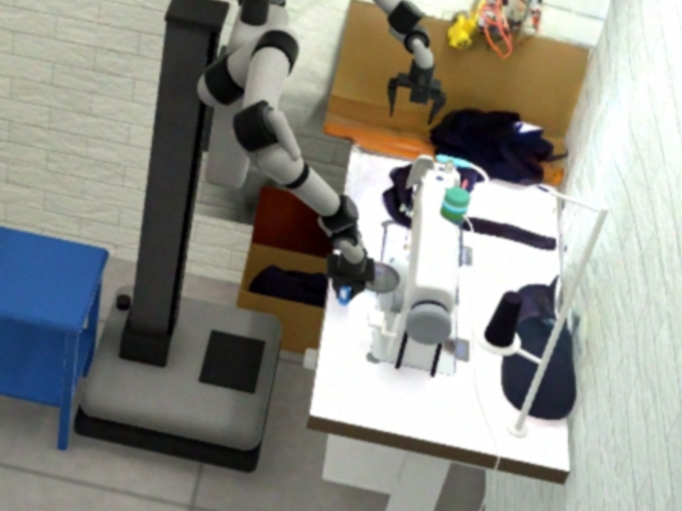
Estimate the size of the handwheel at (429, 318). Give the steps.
True size ≈ 10.1 cm
Edge pixels: (429, 295), (429, 345)
Size in pixels = 345 - 295 = 50 px
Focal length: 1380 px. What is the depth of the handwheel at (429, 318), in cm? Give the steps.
Depth = focal length * true size / size in pixels = 1380 * 10.1 / 50 = 278.8 cm
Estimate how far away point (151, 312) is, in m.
3.526
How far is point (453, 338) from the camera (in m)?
2.983
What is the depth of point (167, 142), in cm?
318.9
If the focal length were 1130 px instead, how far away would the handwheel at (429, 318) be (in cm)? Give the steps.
Depth = focal length * true size / size in pixels = 1130 * 10.1 / 50 = 228.3 cm
